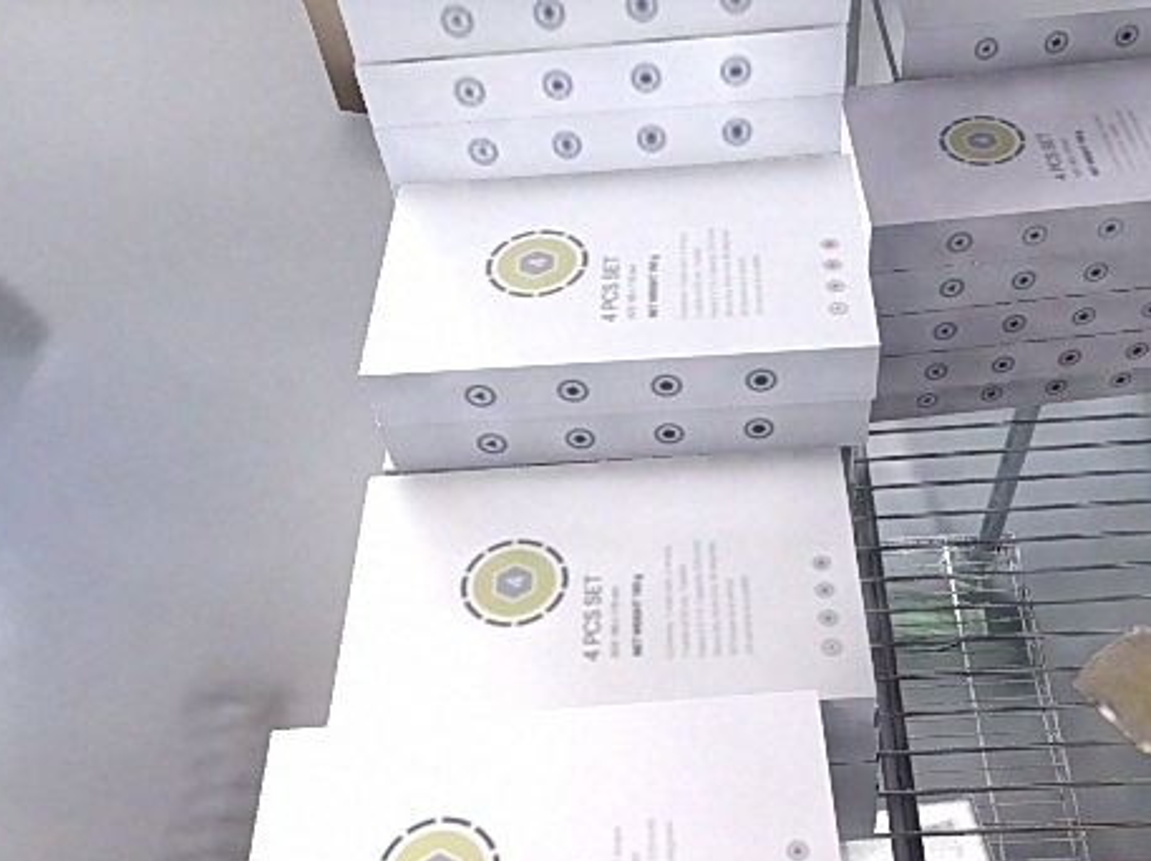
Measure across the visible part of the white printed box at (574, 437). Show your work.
Real size ≈ 19.1 cm
Endpoints: (385, 448), (868, 422)
Size in the image = √((868 − 385)² + (448 − 422)²) = 484 px
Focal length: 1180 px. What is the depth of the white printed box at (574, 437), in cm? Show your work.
Distance = focal length × real size ÷ size in the image = 1180 × 19.1 ÷ 484 = 46.6 cm
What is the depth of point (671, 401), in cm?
44.8
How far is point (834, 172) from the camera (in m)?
0.485
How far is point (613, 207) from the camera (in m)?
0.484
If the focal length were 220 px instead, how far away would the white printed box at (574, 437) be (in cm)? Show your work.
Distance = focal length × real size ÷ size in the image = 220 × 19.1 ÷ 484 = 8.7 cm
